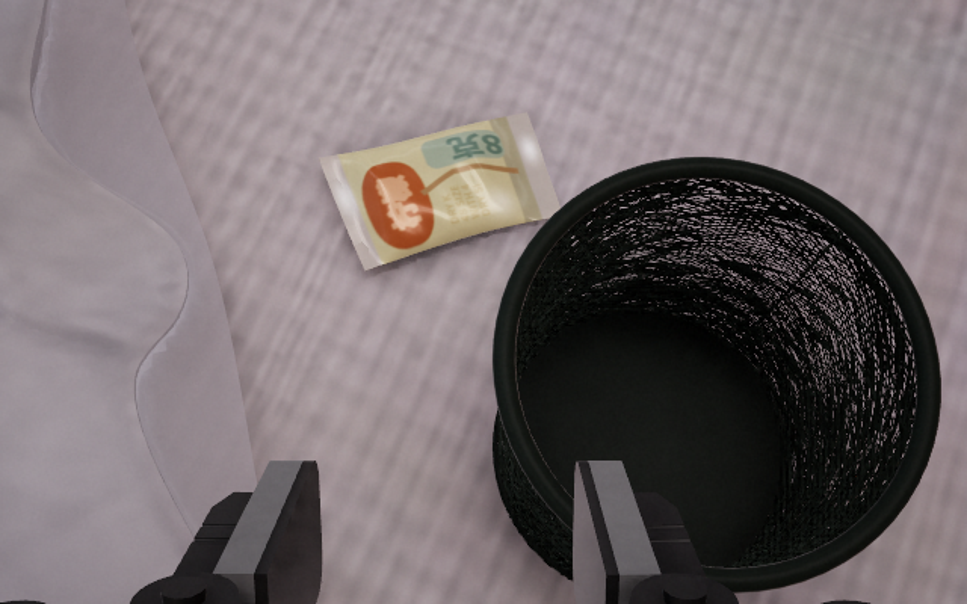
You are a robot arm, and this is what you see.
* **the yellow candy packet at (431, 180) side-to-side offset from the jaws:** Left: 0.010 metres
* **the yellow candy packet at (431, 180) vertical alignment error from the tool axis, hand camera:** Up: 0.026 metres
* **the black mesh pen holder at (661, 419) distance to camera:** 0.309 metres
* **offset to the point at (674, 237), gripper frame:** Right: 0.052 metres, then up: 0.022 metres, then forward: 0.112 metres
* **vertical error from the tool axis to the point at (451, 160), wrist view:** Up: 0.031 metres
